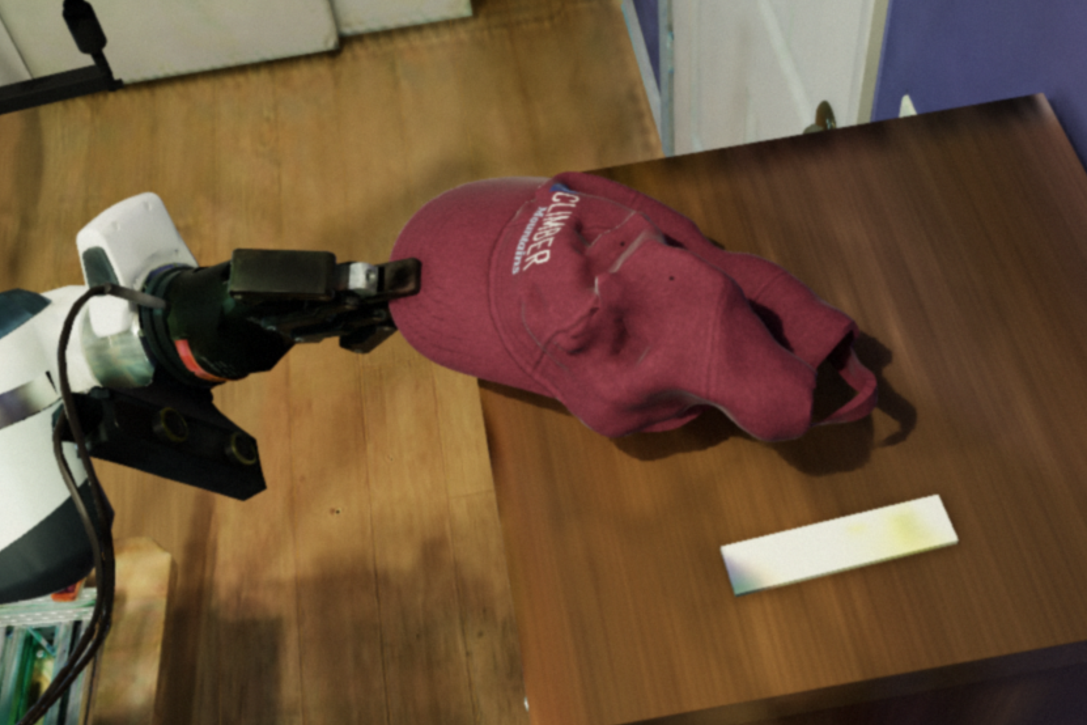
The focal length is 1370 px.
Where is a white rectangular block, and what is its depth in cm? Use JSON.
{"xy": [763, 558], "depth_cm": 73.2}
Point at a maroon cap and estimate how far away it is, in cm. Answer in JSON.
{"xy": [504, 282], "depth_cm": 75.6}
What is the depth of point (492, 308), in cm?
75.6
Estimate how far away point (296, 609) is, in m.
2.330
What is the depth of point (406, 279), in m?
0.786
